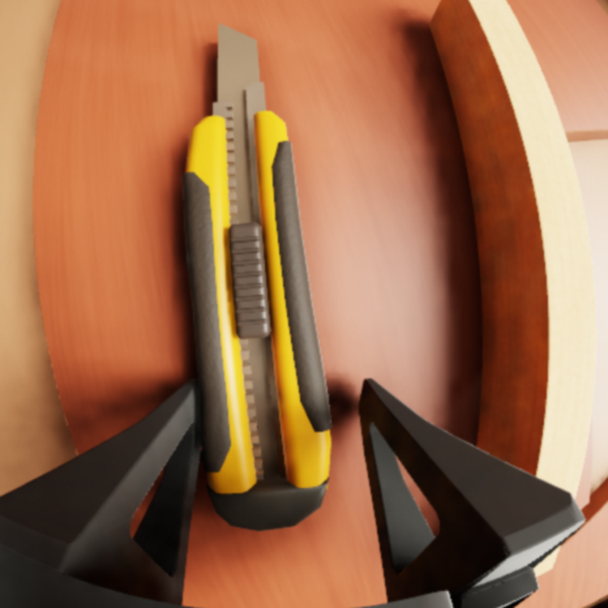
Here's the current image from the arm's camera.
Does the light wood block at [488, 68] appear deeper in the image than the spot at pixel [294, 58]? No.
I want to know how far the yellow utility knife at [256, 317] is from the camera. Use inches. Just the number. 3.7
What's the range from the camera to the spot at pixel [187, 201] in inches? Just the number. 3.8
